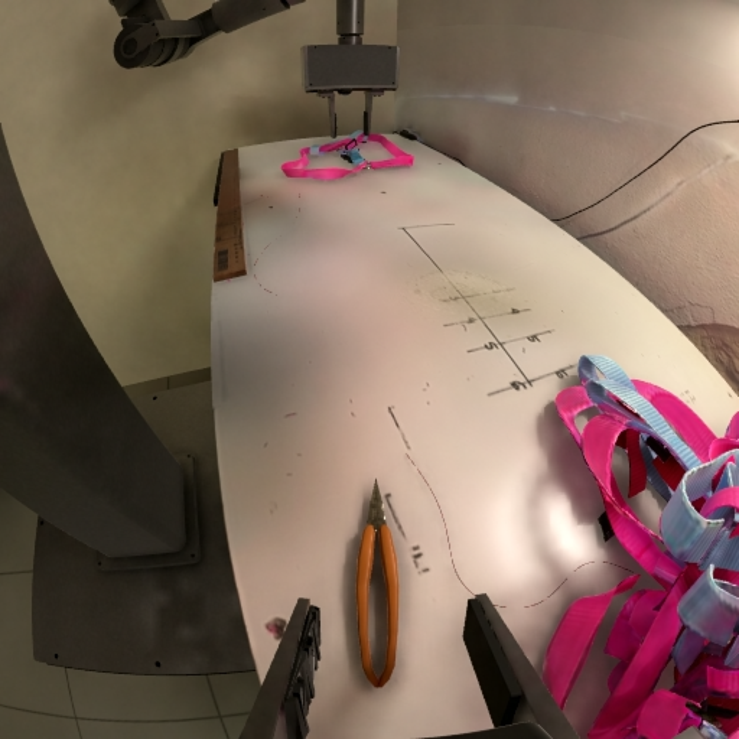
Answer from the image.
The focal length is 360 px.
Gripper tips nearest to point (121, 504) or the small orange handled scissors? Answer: The small orange handled scissors.
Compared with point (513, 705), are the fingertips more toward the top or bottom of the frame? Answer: Top.
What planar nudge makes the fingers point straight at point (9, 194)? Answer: 297 millimetres to the left and 229 millimetres up.
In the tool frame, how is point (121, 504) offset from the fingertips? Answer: 274 millimetres to the left, 56 millimetres down and 205 millimetres forward.
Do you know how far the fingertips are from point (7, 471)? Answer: 371 millimetres.
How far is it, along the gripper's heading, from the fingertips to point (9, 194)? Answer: 57 millimetres.
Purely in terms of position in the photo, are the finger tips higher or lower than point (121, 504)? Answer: Lower.
